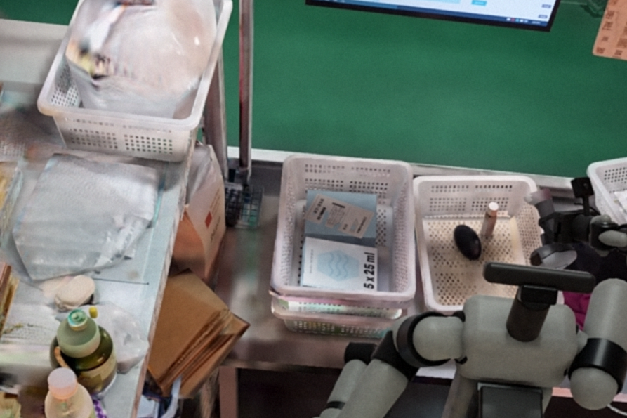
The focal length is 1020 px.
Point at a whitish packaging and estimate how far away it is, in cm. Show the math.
Position in the image: (114, 198)
Endpoints: (20, 213), (142, 233)
Size in the image = √((142 - 20)² + (233 - 213)²) = 124 px
Physical size ≈ 21.9 cm
Depth = focal length × physical size / size in the image = 1020 × 21.9 / 124 = 180.1 cm
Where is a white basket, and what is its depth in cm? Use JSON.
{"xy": [423, 233], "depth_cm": 236.7}
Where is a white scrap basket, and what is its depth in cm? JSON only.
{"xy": [602, 202], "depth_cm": 261.9}
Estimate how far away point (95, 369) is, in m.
1.619
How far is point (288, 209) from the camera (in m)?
2.376
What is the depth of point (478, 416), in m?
1.790
